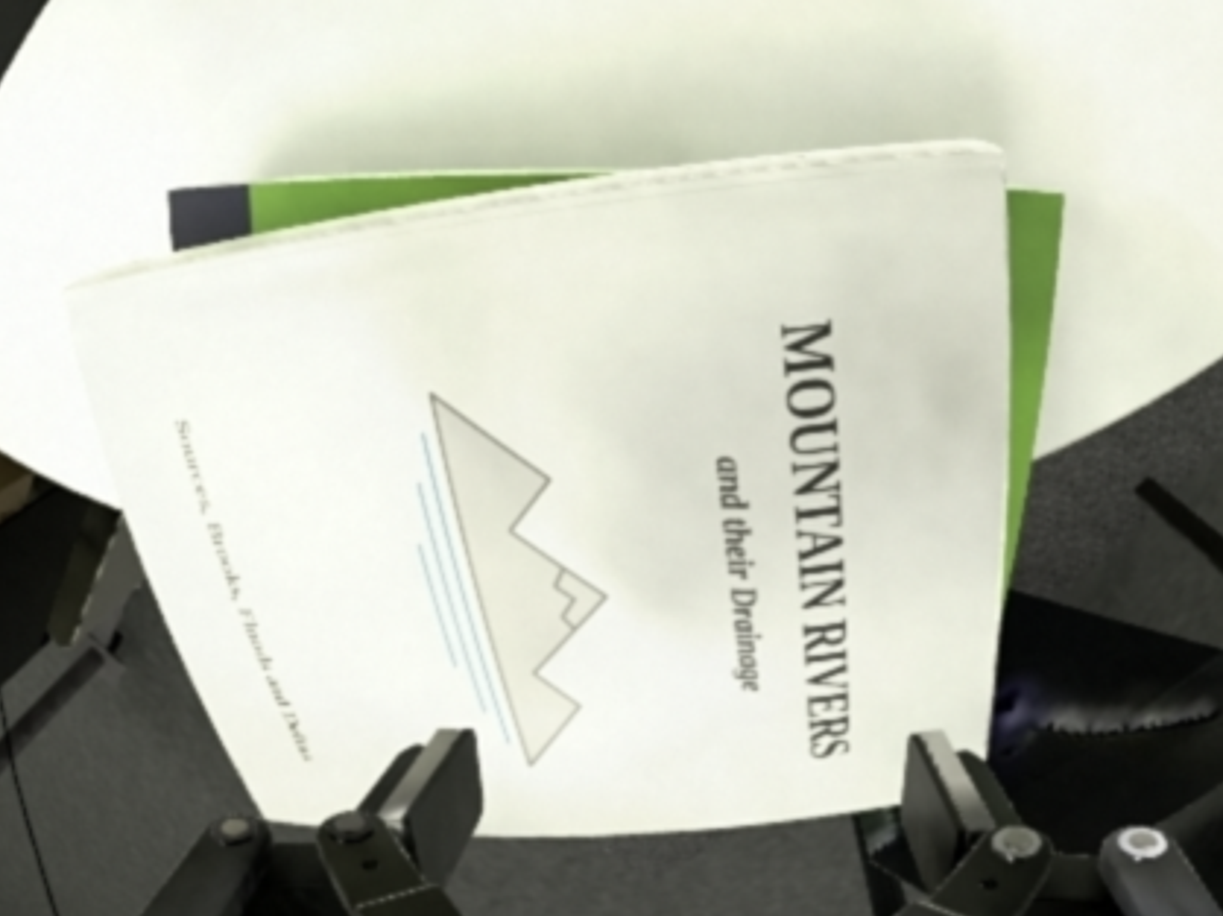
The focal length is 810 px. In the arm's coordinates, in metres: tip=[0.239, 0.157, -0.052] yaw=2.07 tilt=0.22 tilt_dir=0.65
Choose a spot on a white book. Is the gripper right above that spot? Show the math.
White book: pixel (367, 507)
Going straight down, the gripper lands at: (690, 648)
Gap right in the picture: about -0.077 m
Gap up in the picture: about 0.038 m
Picture right, in the arm's axes = (cos(yaw), sin(yaw)) = (cos(2.07), sin(2.07)) = (-0.479, 0.878)
Picture up, in the arm's axes = (-sin(yaw), cos(yaw)) = (-0.878, -0.479)
Move = gap right * picture right + gap up * picture up = -0.077 * (-0.479, 0.878) + 0.038 * (-0.878, -0.479) = (0.004, -0.086) m
Goal = tip + move = (0.239, 0.157) + (0.004, -0.086) = (0.243, 0.071) m
Length of the move = sqrt(0.004^2 + (-0.086)^2) = 0.086 m
Lined up (within 0.02 m)? 0.086 >= 0.02, so no
